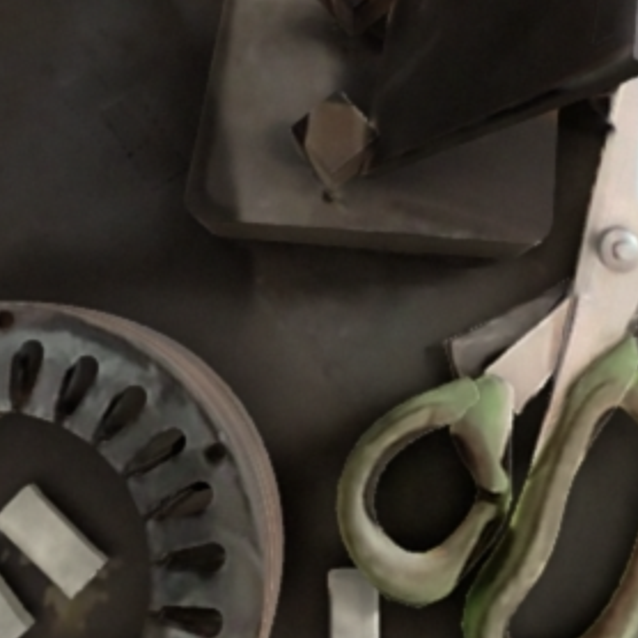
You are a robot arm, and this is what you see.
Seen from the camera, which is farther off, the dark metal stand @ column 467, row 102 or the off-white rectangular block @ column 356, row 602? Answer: The off-white rectangular block
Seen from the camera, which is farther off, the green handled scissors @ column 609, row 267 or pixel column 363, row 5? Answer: The green handled scissors @ column 609, row 267
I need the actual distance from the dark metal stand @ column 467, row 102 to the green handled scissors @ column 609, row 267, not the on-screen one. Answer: 83 mm
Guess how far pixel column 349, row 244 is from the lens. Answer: 151 mm
